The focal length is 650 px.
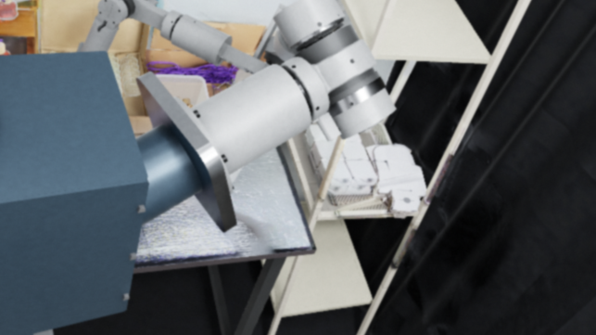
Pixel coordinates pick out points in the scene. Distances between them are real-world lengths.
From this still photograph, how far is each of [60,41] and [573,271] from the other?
118.4cm

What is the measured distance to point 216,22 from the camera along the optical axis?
1.493m

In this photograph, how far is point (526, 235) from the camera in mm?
1392

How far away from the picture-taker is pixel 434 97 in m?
1.749

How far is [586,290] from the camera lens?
1237 millimetres

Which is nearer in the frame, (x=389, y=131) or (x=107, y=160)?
(x=107, y=160)

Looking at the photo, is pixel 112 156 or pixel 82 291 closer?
pixel 112 156

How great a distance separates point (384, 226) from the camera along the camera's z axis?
200.2 centimetres

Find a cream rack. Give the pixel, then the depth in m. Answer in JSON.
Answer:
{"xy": [431, 28], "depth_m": 1.423}

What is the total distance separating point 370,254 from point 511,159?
2.566 feet

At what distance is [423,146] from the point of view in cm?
177.1

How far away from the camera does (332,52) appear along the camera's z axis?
0.713 m

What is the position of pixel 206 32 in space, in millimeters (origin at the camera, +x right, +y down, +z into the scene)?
(-151, -226, 1094)

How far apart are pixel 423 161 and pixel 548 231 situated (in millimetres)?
492

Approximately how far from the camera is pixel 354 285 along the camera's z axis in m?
2.016

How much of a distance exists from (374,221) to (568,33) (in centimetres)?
97.0

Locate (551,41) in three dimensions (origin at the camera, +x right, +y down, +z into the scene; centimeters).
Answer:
(52.7, -26.1, 129.6)

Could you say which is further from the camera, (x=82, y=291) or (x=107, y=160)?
(x=82, y=291)
